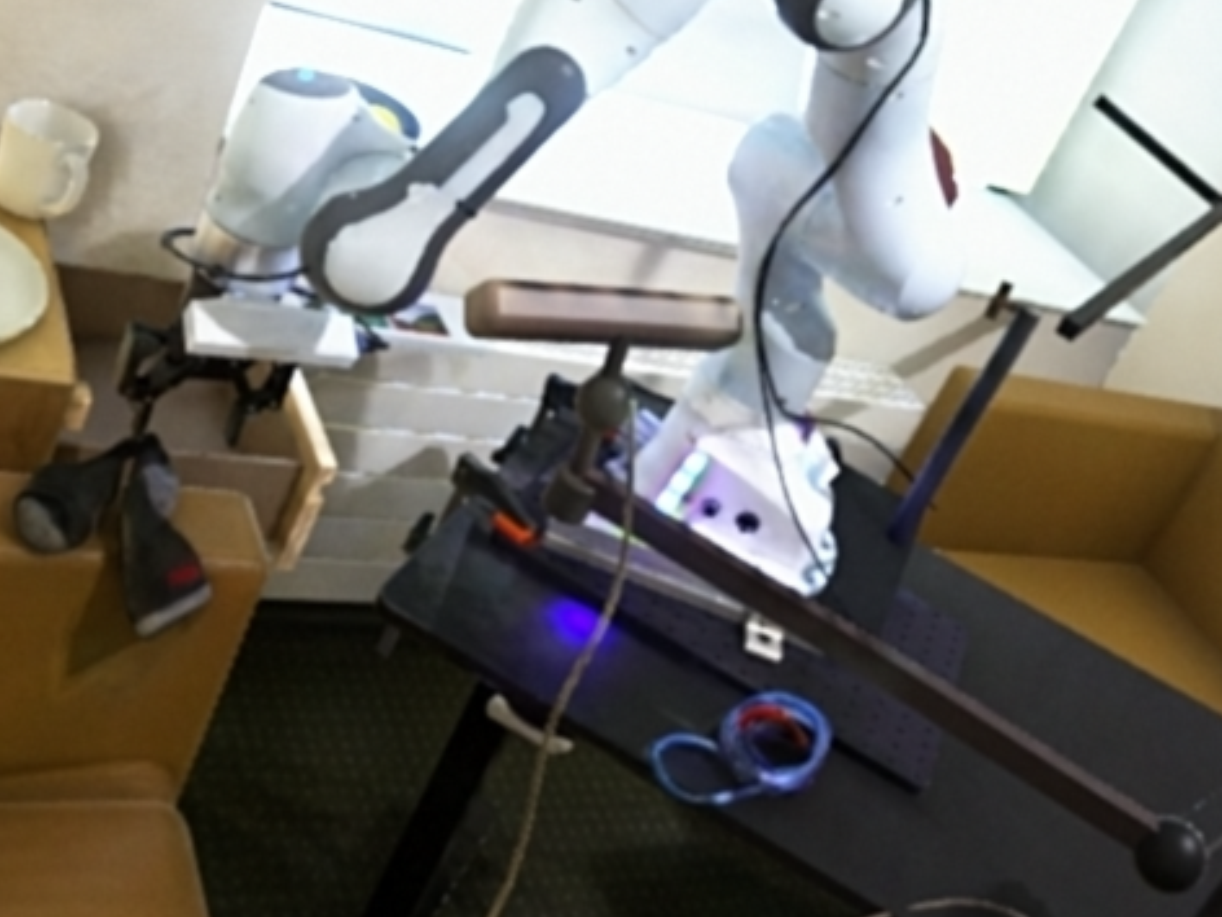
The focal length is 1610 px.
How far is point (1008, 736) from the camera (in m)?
0.881
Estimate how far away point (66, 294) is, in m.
1.805
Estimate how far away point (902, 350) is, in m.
2.627
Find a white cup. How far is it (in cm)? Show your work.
Location: (50, 164)
Edge pixels: (29, 217), (56, 106)
Size in the image = √((56 - 29)² + (217 - 106)²) = 114 px
True size ≈ 12.4 cm
Distance = focal length × true size / size in the image = 1610 × 12.4 / 114 = 175.1 cm
